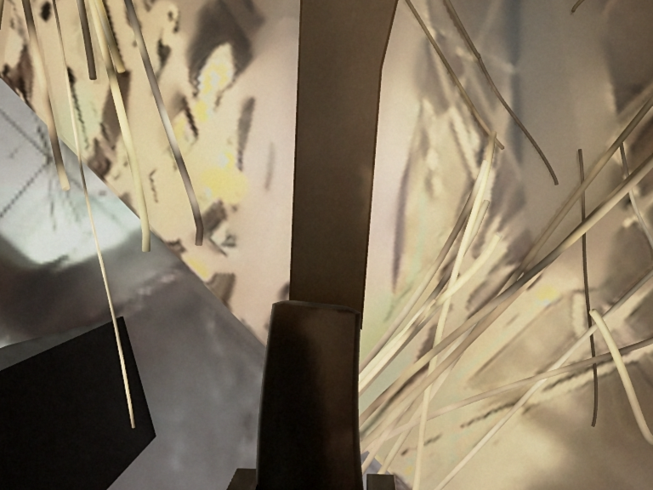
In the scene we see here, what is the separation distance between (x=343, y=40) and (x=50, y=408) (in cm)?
43.3

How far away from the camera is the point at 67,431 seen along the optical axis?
492 millimetres

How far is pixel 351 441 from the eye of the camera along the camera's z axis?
13.9cm

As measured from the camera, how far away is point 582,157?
0.21 m

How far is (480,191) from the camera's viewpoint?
0.21 metres

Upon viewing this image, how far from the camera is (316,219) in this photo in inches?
5.71

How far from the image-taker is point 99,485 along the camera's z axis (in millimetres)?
519

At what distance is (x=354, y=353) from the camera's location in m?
0.14

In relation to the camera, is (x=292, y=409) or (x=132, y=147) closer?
(x=292, y=409)

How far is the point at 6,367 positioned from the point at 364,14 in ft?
1.31

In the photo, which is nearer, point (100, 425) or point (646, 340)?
point (646, 340)

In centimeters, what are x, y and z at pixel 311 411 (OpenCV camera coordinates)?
(-0.3, 3.6, 13.7)

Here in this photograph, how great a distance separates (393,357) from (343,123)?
9.5 centimetres

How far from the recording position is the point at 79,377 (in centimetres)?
53.0

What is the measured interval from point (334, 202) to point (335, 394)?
0.04 m

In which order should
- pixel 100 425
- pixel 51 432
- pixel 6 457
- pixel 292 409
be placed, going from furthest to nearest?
1. pixel 100 425
2. pixel 51 432
3. pixel 6 457
4. pixel 292 409

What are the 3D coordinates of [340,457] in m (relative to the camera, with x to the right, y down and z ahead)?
(0.003, 0.047, 0.138)
